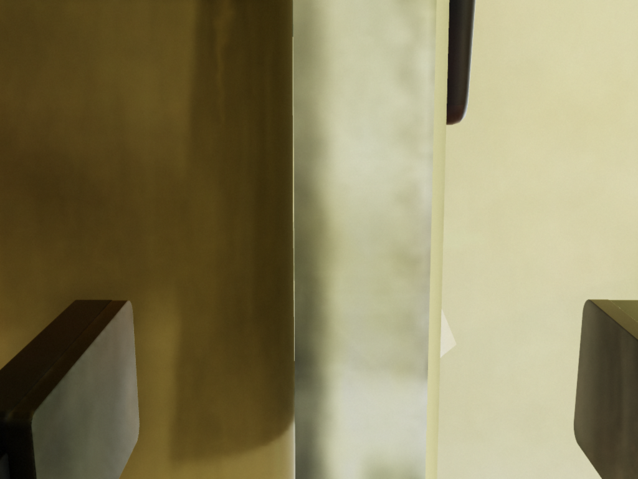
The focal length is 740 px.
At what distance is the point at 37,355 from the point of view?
83mm

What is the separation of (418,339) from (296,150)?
0.037 metres

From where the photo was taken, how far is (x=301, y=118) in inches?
4.62

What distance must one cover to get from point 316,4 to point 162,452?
9.9cm

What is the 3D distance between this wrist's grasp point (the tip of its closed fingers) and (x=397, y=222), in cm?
2.2

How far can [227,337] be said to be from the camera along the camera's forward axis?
160 millimetres

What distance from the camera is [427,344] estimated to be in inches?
4.80

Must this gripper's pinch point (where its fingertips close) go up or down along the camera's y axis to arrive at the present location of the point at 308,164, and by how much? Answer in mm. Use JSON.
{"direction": "up", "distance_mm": 29}

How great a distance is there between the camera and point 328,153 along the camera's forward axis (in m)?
0.118

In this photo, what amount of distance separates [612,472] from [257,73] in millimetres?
99

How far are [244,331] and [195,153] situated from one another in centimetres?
4.2

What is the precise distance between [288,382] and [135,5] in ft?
0.320

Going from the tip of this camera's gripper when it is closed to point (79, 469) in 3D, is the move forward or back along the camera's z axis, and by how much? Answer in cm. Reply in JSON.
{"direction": "back", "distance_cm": 3.1}

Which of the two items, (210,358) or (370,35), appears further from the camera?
(210,358)

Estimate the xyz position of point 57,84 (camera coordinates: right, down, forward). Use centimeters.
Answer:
(-4.6, -2.7, 13.1)

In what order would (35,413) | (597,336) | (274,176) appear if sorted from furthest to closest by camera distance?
(274,176)
(597,336)
(35,413)

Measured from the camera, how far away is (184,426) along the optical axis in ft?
0.522

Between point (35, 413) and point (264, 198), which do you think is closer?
point (35, 413)

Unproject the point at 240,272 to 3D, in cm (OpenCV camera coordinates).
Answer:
(-1.7, 0.7, 15.9)

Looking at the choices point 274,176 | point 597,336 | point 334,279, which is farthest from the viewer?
point 274,176

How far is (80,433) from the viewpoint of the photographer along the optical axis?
0.082 m

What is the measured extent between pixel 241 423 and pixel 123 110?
0.248ft

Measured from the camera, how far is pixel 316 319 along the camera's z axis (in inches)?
4.78

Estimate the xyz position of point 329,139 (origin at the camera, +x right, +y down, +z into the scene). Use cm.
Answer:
(0.2, -1.6, 11.8)

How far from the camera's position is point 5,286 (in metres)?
0.139

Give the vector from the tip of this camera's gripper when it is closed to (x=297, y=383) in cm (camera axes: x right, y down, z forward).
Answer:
(-0.9, 0.7, 0.9)

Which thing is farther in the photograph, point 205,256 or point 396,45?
point 205,256
